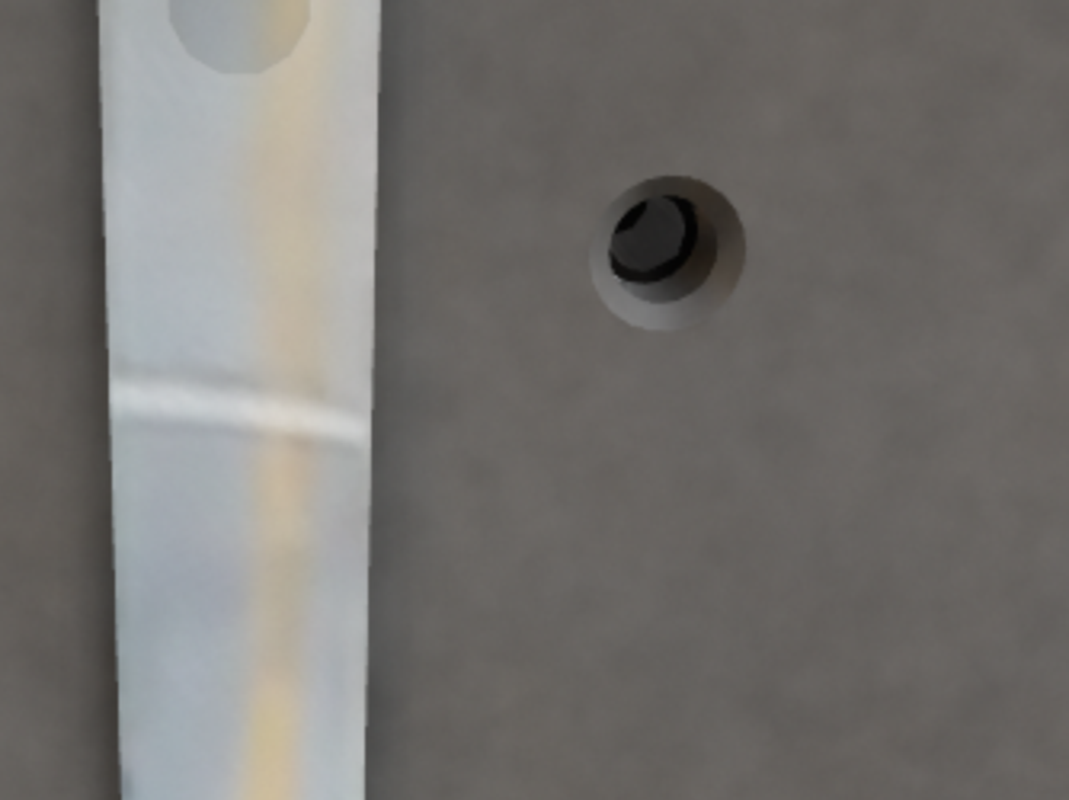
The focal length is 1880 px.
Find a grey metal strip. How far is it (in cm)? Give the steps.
Location: (206, 270)
Endpoints: (115, 556), (368, 556)
Size in pixels = 368 − 115 = 253 px
Actual size ≈ 2.1 cm
Distance from the camera = focal length × actual size / size in pixels = 1880 × 2.1 / 253 = 15.6 cm
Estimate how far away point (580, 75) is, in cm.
14.8
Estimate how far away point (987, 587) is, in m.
0.163
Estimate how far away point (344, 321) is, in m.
0.152
